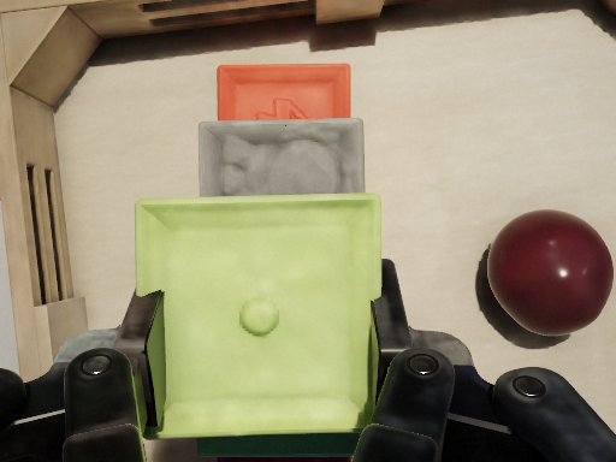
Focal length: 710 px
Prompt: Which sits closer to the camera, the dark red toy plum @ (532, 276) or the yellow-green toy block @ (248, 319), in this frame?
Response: yellow-green toy block

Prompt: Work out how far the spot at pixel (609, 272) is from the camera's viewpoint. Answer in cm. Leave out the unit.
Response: 29.2

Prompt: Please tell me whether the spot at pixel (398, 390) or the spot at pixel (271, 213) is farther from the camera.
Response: spot at pixel (271, 213)

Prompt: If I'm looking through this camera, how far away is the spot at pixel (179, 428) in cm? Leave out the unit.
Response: 15.5

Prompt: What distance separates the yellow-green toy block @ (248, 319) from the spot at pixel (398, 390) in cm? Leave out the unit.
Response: 4.3

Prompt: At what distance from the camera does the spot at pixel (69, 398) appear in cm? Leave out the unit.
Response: 12.1

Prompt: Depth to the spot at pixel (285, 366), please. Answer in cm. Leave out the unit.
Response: 15.8

